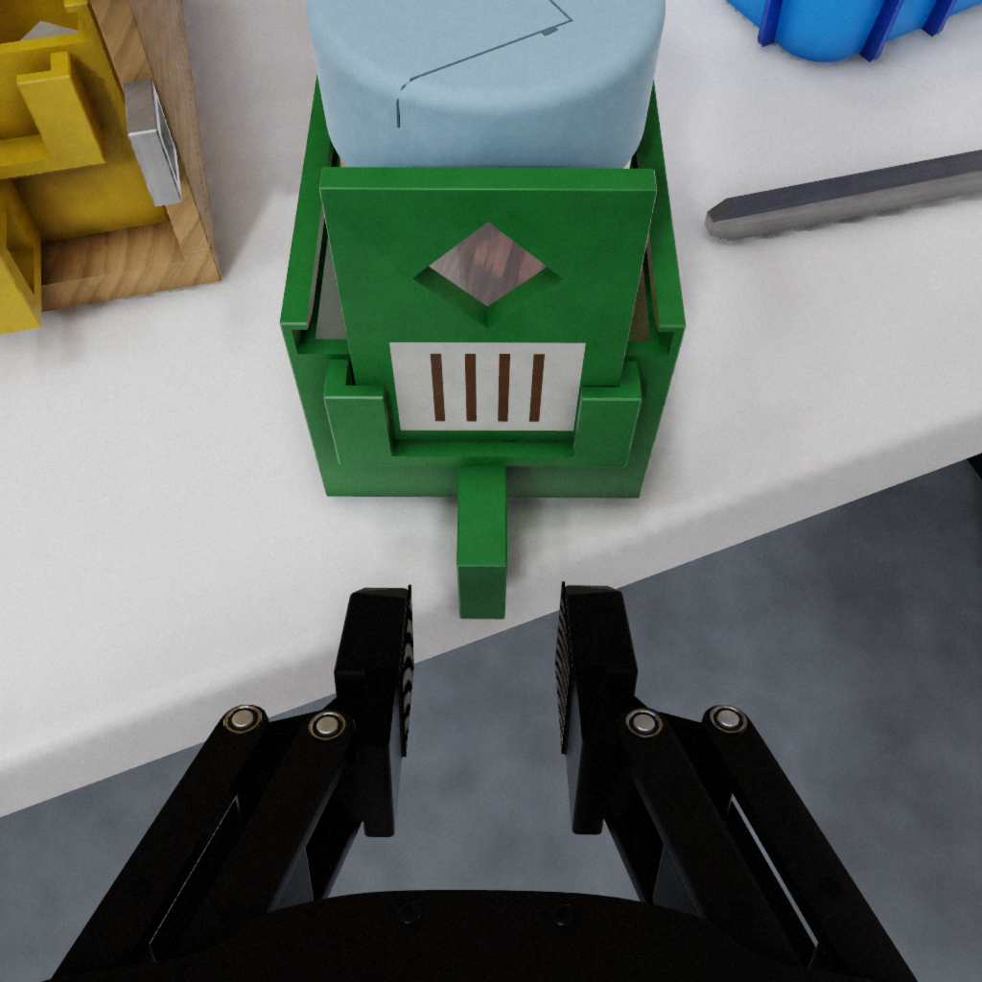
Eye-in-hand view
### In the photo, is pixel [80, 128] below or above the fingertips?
above

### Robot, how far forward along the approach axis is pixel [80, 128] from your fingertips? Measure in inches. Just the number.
2.9

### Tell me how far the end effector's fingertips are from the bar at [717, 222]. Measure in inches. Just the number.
4.6

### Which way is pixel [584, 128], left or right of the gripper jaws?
right

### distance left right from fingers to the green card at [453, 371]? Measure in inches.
0.2 to the left

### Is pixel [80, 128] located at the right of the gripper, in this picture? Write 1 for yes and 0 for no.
0

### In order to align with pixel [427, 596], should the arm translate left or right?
left

